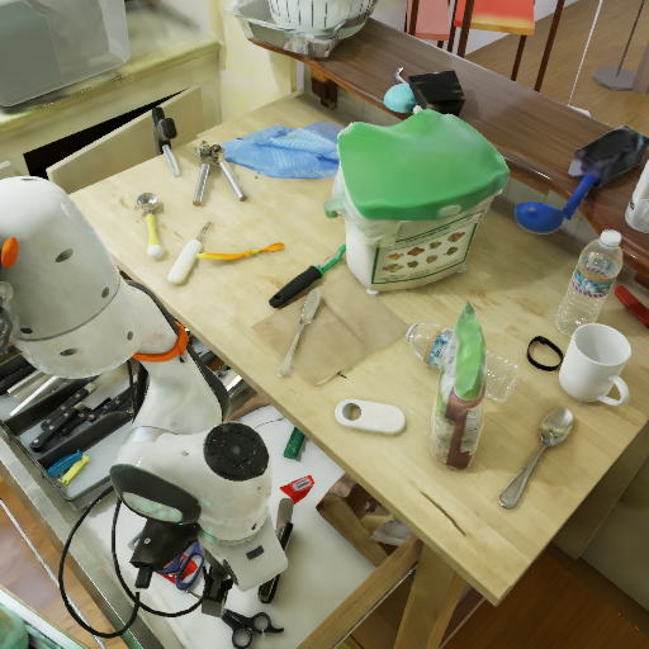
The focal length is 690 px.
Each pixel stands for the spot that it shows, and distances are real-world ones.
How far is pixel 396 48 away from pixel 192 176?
20.65 inches

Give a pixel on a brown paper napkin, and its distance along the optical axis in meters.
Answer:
[372, 326], 1.144 meters

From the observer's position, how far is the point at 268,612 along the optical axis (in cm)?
100.6

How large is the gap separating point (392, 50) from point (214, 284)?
687mm

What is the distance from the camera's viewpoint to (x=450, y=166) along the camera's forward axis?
42.20 inches

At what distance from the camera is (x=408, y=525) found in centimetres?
92.1

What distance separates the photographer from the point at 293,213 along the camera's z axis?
1346mm

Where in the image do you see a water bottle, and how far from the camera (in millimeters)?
(600, 279), 1039 millimeters

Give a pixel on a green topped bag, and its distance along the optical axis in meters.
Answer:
[448, 427], 0.902 meters

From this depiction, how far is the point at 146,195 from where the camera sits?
1.35 meters

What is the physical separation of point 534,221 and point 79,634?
4.599 ft

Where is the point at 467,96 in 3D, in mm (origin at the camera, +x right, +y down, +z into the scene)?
(281, -449, 1367)

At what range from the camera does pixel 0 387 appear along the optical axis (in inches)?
48.73

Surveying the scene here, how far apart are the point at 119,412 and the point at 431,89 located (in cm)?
81.0

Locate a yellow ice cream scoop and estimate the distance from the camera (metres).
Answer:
(147,202), 1.349 metres

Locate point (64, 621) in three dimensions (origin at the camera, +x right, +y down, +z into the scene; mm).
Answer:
(-628, 717, 1672)

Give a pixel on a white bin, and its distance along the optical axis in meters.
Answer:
(407, 175), 1.053 meters

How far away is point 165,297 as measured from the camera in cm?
117.9

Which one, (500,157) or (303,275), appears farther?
(303,275)

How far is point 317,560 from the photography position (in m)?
1.06

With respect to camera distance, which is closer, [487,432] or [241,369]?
[487,432]

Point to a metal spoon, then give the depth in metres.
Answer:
(558, 418), 1.020 metres

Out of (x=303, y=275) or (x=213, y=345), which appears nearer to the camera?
(x=213, y=345)
